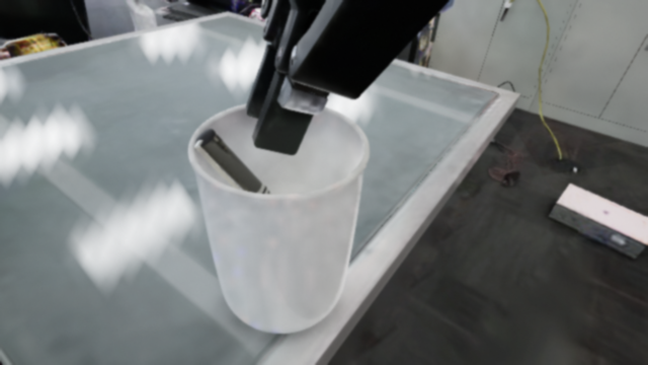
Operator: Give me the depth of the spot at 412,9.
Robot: It's about 10.1 cm away.
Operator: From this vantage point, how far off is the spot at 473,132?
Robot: The camera is 45.5 cm from the spot at 473,132.
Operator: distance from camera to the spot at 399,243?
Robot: Approximately 29.9 cm.
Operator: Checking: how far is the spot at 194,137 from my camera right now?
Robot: Roughly 17.8 cm from the viewpoint.
